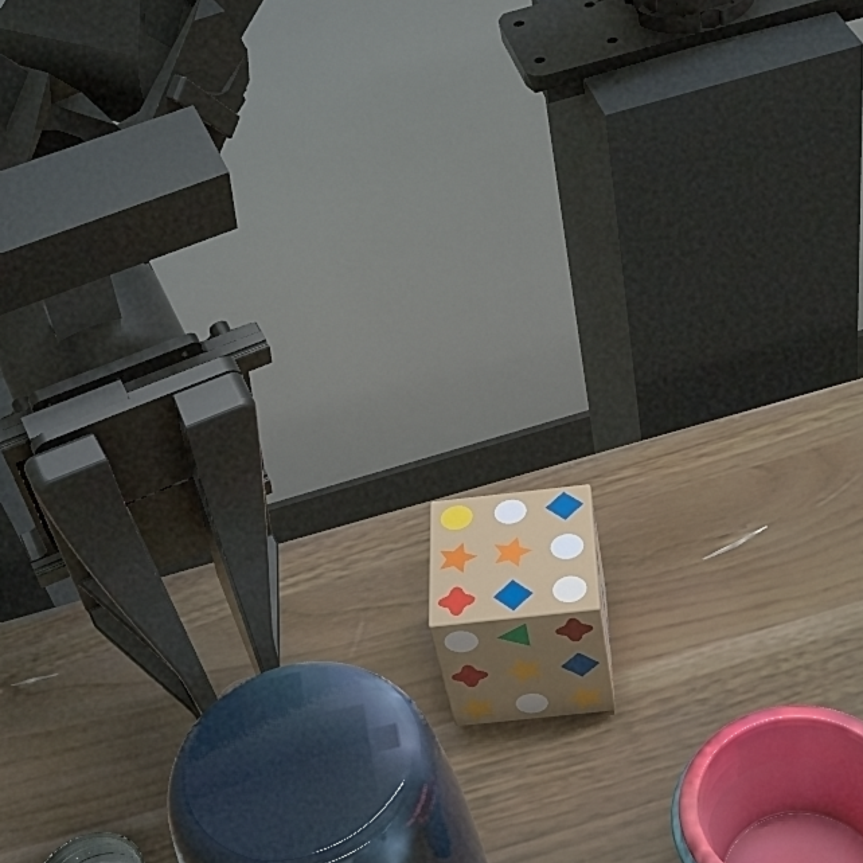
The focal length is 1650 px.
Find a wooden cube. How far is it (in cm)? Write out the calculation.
Location: (524, 619)
Edge pixels: (505, 493), (528, 719)
Span in the image = √((528 - 505)² + (719 - 493)²) = 227 px
Physical span ≈ 7.9 cm
Depth = focal length · physical span / span in the image = 1650 · 7.9 / 227 = 57.4 cm
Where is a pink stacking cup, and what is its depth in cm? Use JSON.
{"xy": [804, 776], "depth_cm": 51.8}
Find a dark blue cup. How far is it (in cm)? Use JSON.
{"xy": [325, 769], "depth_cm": 42.7}
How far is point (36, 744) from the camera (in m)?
0.60
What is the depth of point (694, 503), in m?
0.64
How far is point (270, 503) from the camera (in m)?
1.76
